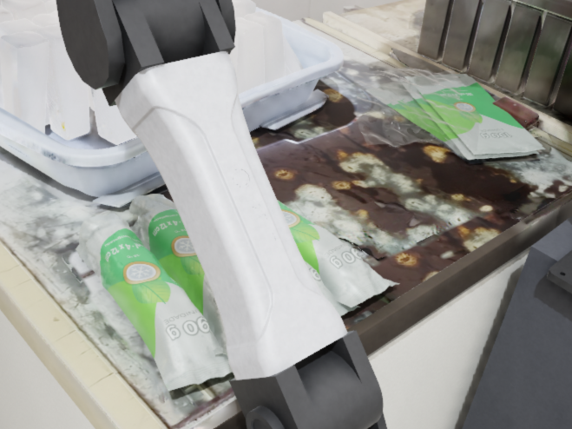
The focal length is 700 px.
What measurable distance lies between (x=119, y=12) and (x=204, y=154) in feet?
0.302

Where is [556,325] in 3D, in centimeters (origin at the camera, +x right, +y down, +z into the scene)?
(31.8, 13.0, 80.4)

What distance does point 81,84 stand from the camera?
849 millimetres

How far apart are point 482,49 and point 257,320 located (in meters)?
0.842

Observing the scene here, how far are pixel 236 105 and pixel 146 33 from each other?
0.221ft

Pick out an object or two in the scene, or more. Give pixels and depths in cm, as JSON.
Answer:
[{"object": "green silver plastic bag", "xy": [108, 239], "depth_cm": 66.5}]

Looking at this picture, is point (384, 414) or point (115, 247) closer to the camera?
point (115, 247)

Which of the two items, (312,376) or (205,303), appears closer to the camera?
(312,376)

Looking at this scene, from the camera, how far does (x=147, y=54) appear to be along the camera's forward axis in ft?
1.355

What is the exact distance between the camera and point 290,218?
2.358 feet

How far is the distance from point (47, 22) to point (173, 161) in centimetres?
49.8

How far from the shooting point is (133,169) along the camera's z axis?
0.777m

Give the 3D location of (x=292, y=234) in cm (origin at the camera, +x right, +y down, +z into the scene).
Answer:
(0.7, 2.0, 69.9)

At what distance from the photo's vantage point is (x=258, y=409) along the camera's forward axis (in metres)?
0.424

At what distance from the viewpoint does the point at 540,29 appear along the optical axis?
1054 millimetres

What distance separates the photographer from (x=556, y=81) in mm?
1060

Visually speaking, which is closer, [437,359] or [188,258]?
[188,258]

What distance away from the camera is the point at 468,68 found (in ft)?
3.834
